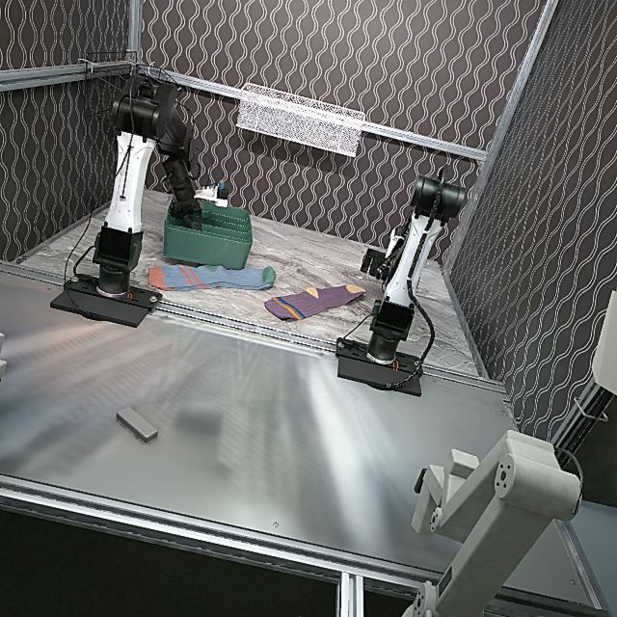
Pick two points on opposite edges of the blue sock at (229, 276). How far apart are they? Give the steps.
True span ≈ 32.4 cm
Endpoints: (148, 276), (276, 276)
Span in the image = 276 - 148 = 128 px
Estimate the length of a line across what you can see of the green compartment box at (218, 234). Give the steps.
True span ≈ 23.5 cm
Endpoints: (163, 224), (252, 241)
Span in the image = sqrt((252 - 163)^2 + (241 - 224)^2) = 91 px
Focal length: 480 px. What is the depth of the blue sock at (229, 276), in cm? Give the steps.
Distance from the camera = focal length * true span / span in the image = 480 * 32.4 / 128 = 121.5 cm
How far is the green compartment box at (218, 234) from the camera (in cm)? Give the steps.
Distance from the camera = focal length * true span / span in the image = 480 * 23.5 / 91 = 124.0 cm
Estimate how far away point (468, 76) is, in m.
1.519
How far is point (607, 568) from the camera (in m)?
0.742
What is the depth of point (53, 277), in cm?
110.8
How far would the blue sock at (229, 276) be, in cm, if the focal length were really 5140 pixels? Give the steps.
Distance from the camera = focal length * true span / span in the image = 5140 * 32.4 / 128 = 1301.1 cm
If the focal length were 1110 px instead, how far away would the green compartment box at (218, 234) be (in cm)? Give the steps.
Distance from the camera = focal length * true span / span in the image = 1110 * 23.5 / 91 = 286.6 cm
